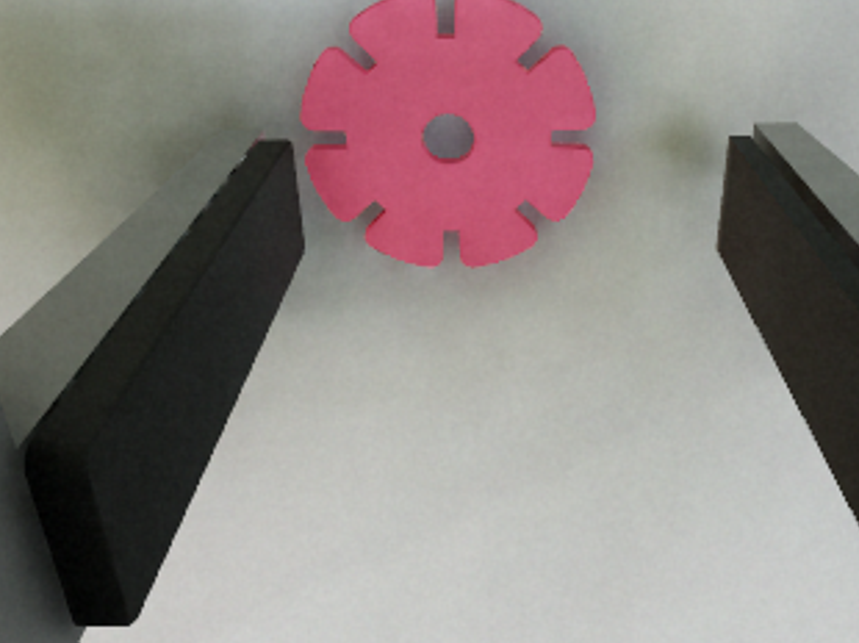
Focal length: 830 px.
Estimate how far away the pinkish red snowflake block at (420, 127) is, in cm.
9.2
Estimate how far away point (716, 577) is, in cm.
12.3
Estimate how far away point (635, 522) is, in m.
0.118
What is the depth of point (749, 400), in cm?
10.9
